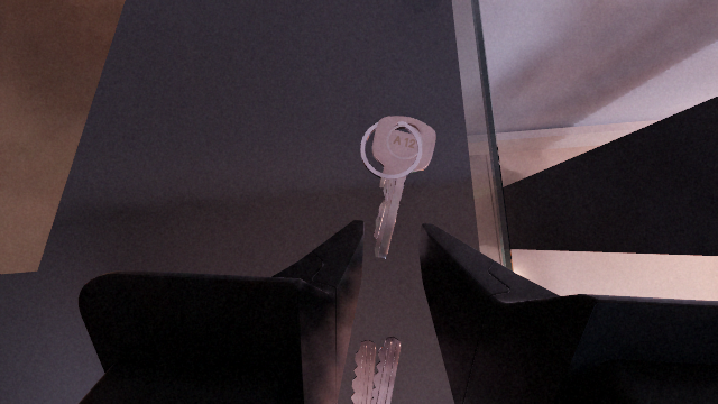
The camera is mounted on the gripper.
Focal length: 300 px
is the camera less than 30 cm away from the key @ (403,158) Yes
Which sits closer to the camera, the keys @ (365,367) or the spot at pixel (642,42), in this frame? keys @ (365,367)
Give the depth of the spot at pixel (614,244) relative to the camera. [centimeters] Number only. 39.1
